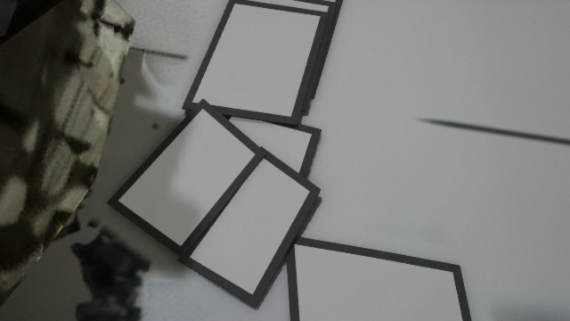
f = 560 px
length (the white panel located at (258, 251)) (centimetres)	12
the white panel located at (258, 251) width (centimetres)	7
the white panel located at (258, 251) depth (centimetres)	46
